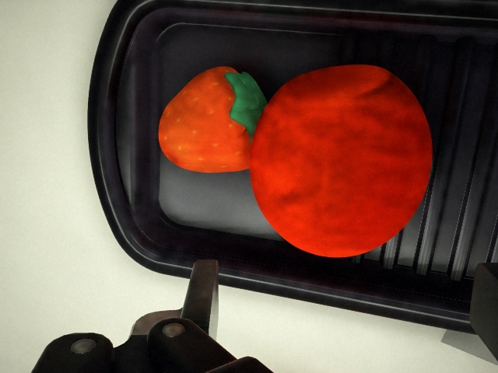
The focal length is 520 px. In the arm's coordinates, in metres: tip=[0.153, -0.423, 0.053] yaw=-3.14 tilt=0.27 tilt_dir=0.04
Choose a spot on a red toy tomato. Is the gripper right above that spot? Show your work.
Red toy tomato: at (326, 197)
Where the gripper would land: (349, 232)
Error right in the picture ≈ -0.009 m
Error up in the picture ≈ 0.016 m
Picture right, in the arm's axes = (cos(yaw), sin(yaw)) = (cos(-3.14), sin(-3.14)) = (-1.000, -0.002)
Picture up, in the arm's axes = (-sin(yaw), cos(yaw)) = (0.002, -1.000)
Move = error right * picture right + error up * picture up = -0.009 * (-1.000, -0.002) + 0.016 * (0.002, -1.000) = (0.009, -0.016) m
New position = tip + move = (0.153, -0.423) + (0.009, -0.016) = (0.162, -0.439) m
Length of the move = sqrt(0.009^2 + (-0.016)^2) = 0.018 m
Lined up (within 0.02 m)? 0.018 < 0.02, so yes
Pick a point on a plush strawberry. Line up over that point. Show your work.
Plush strawberry: at (193, 130)
Where the gripper would land: (349, 232)
Error right in the picture ≈ -0.072 m
Error up in the picture ≈ 0.032 m
Picture right, in the arm's axes = (cos(yaw), sin(yaw)) = (cos(-3.14), sin(-3.14)) = (-1.000, -0.002)
Picture up, in the arm's axes = (-sin(yaw), cos(yaw)) = (0.002, -1.000)
Move = error right * picture right + error up * picture up = -0.072 * (-1.000, -0.002) + 0.032 * (0.002, -1.000) = (0.072, -0.032) m
New position = tip + move = (0.153, -0.423) + (0.072, -0.032) = (0.225, -0.455) m
Length of the move = sqrt(0.072^2 + (-0.032)^2) = 0.079 m
Lined up already (within 0.02 m)? 0.079 >= 0.02, so no
